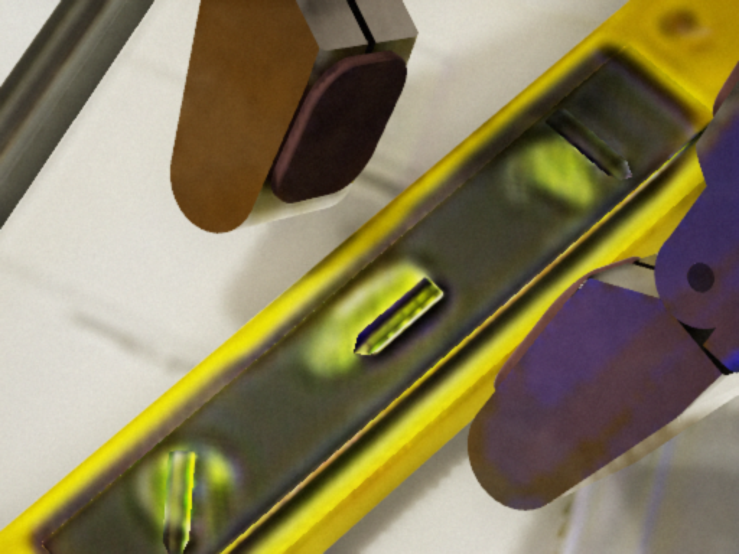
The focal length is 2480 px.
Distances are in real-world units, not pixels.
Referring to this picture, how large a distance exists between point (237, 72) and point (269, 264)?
5.5 cm

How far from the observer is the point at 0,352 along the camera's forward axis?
1.628 feet

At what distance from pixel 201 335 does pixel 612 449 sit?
0.335ft

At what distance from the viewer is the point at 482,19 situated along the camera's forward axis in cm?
52.8

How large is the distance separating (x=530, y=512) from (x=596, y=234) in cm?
5.6

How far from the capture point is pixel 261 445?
1.524ft

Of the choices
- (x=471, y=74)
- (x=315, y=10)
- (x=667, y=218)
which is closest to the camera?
(x=315, y=10)

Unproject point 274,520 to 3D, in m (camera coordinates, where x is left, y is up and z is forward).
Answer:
(0.017, -0.045, 0.458)

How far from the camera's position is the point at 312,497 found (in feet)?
1.508

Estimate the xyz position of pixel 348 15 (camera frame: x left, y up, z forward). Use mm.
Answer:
(4, 49, 461)

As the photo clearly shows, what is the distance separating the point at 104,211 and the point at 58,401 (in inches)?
1.74

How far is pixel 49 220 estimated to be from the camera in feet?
1.676

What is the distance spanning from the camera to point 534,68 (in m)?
0.522

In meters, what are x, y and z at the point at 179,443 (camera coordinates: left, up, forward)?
(0.036, -0.031, 0.465)

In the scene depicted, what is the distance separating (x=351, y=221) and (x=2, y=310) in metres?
0.073

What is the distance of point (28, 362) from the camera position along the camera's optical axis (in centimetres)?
49.5

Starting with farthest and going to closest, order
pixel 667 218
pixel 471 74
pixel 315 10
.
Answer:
1. pixel 471 74
2. pixel 667 218
3. pixel 315 10

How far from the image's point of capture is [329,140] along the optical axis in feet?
1.531

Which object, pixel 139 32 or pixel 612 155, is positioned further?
pixel 139 32

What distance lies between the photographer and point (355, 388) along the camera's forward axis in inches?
18.48

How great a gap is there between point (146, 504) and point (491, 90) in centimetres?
12.1

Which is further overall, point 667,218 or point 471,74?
point 471,74

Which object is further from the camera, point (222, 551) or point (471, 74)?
point (471, 74)
